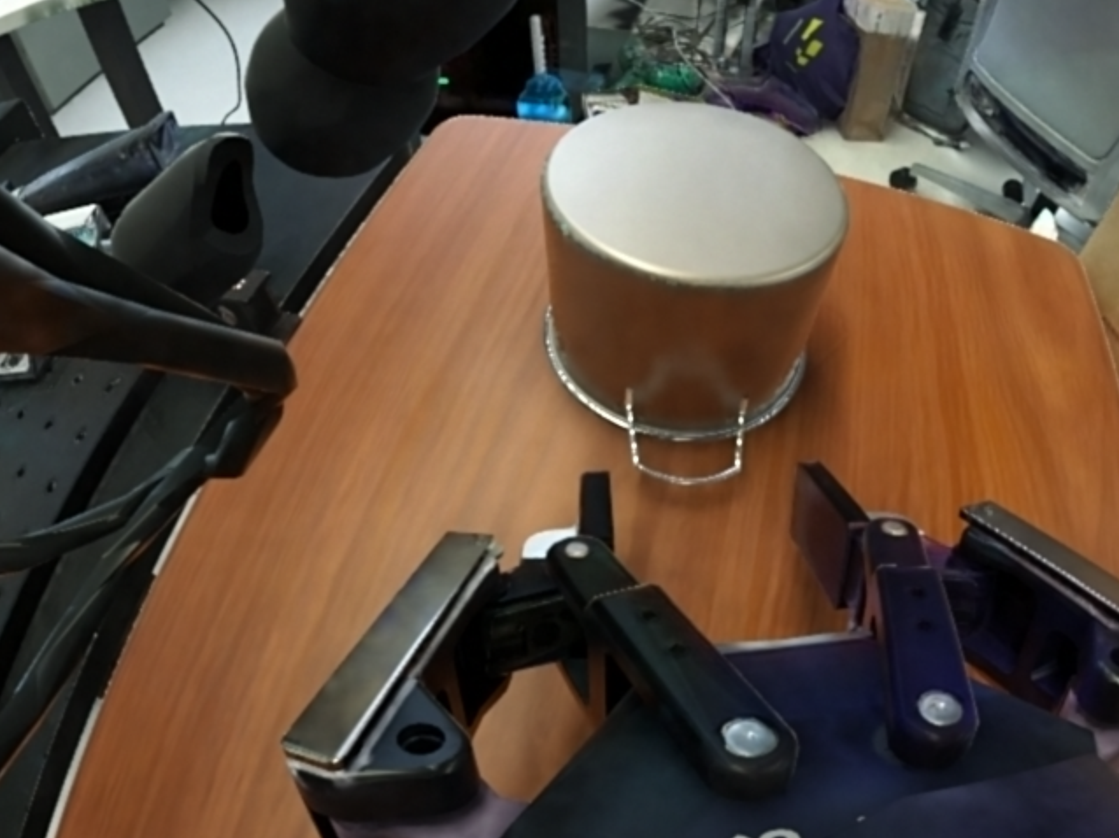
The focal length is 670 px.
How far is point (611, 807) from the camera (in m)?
0.070
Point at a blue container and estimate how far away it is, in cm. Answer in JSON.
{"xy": [541, 100], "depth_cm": 135.5}
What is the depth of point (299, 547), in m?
0.196
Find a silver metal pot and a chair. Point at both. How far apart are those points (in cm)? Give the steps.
Silver metal pot: at (655, 328), depth ≈ 17.3 cm
Chair: at (1095, 72), depth ≈ 74.6 cm
Difference across the image ≈ 104.2 cm
Depth difference = 74.6 - 17.3 = 57.3 cm
Total distance = sqrt(difference across the image^2 + depth difference^2) = sqrt(104.2^2 + 57.3^2) = 118.9 cm
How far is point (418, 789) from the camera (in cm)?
7.2
